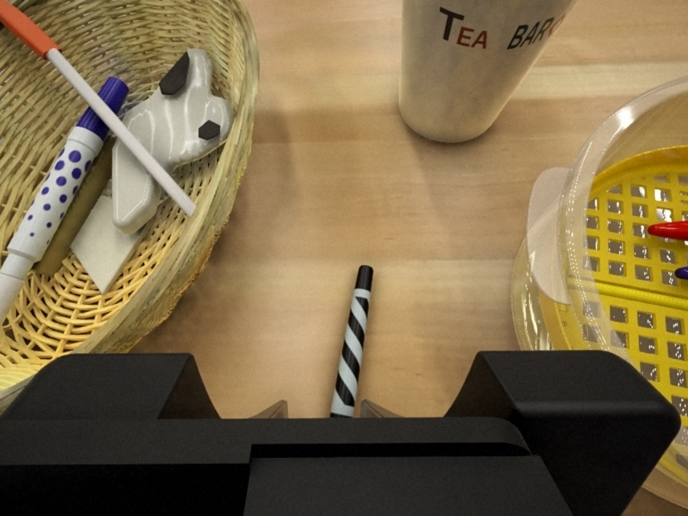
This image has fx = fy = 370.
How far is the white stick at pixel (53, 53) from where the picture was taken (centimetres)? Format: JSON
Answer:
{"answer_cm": 18.2}
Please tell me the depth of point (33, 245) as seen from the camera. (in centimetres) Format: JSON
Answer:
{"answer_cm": 16.8}
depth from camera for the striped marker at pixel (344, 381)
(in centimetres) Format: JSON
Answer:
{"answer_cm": 16.9}
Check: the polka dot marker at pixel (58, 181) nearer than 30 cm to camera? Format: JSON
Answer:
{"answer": true}
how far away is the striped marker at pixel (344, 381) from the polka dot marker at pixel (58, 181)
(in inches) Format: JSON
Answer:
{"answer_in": 6.7}
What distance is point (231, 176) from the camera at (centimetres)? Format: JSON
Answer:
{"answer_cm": 14.8}
